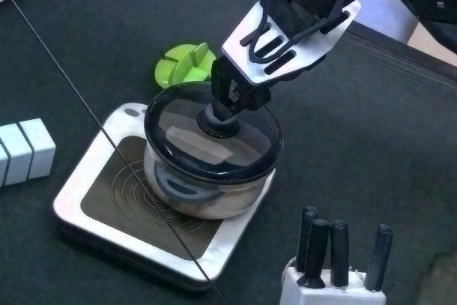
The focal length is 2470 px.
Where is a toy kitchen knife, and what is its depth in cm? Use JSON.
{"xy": [342, 255], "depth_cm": 195.5}
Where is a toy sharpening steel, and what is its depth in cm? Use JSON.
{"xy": [312, 258], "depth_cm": 194.9}
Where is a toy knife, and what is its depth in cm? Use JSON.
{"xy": [370, 284], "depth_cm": 196.5}
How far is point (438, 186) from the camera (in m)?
2.268
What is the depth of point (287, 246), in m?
2.163
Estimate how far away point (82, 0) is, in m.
2.329
